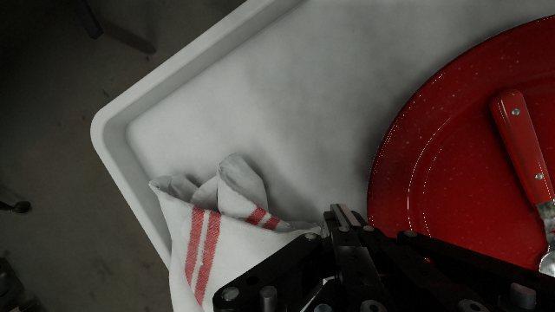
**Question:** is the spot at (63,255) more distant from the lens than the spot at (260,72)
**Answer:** Yes.

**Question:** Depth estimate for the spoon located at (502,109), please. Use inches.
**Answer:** 6.2 inches.

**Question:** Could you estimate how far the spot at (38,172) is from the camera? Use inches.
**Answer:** 49.3 inches.

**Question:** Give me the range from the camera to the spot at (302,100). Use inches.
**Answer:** 7.9 inches.

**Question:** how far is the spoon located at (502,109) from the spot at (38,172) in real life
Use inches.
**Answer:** 72.3 inches.

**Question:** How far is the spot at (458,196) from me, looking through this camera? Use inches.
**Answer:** 7.4 inches.

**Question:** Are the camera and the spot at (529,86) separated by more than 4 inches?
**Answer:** Yes.

